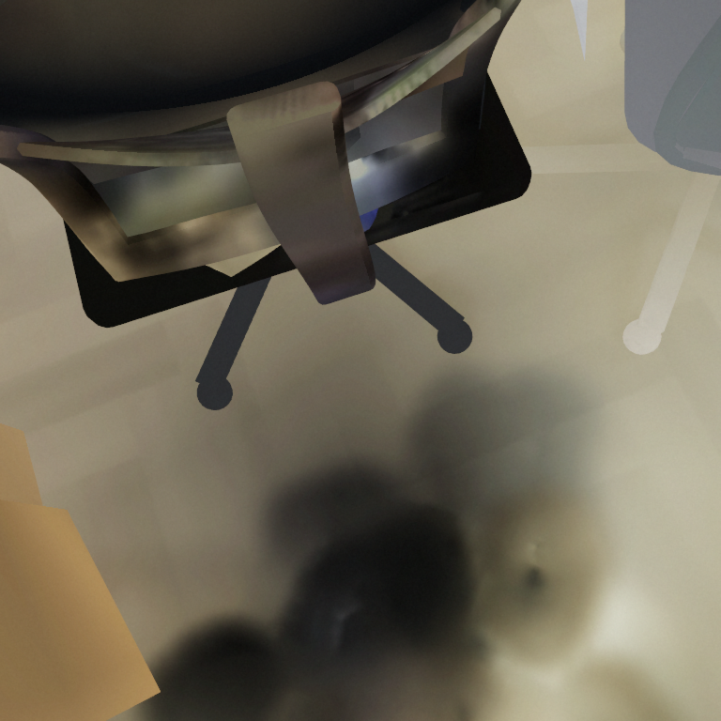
is pixel (398, 278) more distant from the lens than pixel (0, 137)
(yes/no)
Answer: yes
quick q: pixel (525, 171) under 44 centimeters from the cam? (yes/no)
Answer: no
Work out how far pixel (481, 199) is from the camera's viewpoint.
Answer: Somewhere near 72.0 centimeters.
Please compare pixel (224, 158) and pixel (239, 317) and say which is nearer to the camera.
Answer: That's pixel (224, 158).
Next, the distance between pixel (0, 137) and pixel (481, 199).
Answer: It's about 44.6 centimeters.
i need the depth for pixel (479, 33)
Answer: Around 46.1 centimeters.
Determine the distance from pixel (224, 158) to pixel (398, 278).
Answer: About 60.6 centimeters.
